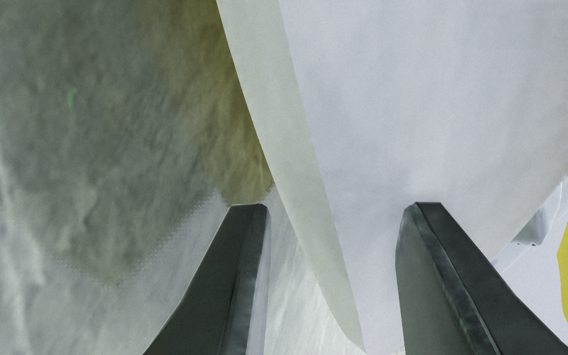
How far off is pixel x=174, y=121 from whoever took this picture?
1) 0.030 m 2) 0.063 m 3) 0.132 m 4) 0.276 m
3

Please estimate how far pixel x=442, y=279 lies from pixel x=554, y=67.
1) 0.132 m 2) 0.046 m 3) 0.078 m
2

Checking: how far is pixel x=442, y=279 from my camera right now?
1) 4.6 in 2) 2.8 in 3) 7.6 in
2

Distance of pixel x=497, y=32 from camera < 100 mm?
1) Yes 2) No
1

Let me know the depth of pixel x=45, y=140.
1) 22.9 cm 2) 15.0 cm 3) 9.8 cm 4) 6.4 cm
3

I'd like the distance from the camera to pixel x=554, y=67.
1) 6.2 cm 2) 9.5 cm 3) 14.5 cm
2

